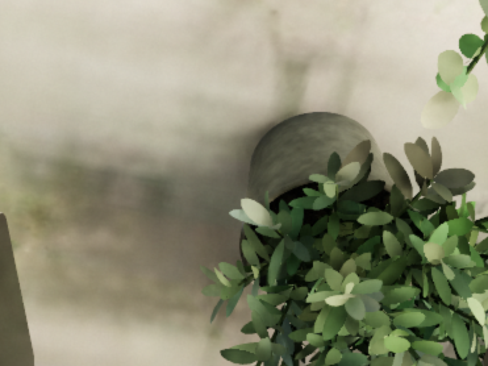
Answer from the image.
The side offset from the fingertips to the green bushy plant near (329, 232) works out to 33 mm to the right.
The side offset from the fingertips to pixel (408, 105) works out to 75 mm to the right.
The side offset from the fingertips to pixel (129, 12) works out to 36 mm to the left.
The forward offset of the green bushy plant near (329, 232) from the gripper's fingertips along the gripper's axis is 107 mm.
